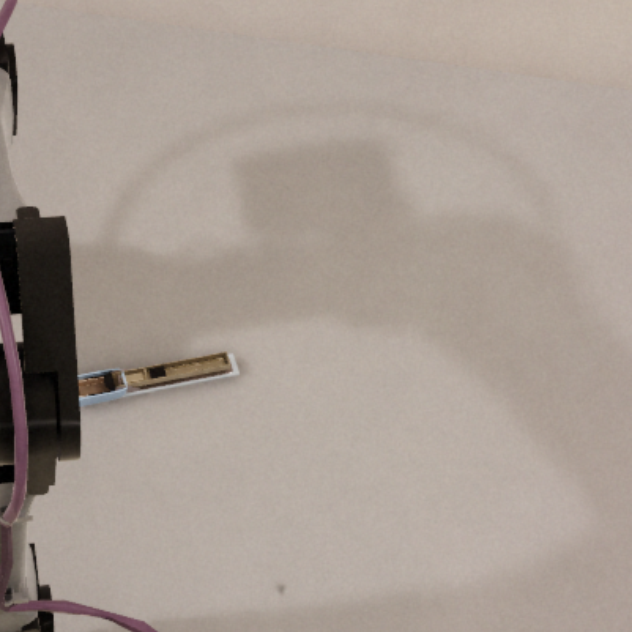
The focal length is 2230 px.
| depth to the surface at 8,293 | 112 cm. |
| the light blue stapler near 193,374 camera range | 157 cm. |
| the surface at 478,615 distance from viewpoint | 152 cm. |
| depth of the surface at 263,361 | 159 cm. |
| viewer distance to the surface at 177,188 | 165 cm. |
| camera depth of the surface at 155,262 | 162 cm. |
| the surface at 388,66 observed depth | 173 cm. |
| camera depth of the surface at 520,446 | 159 cm. |
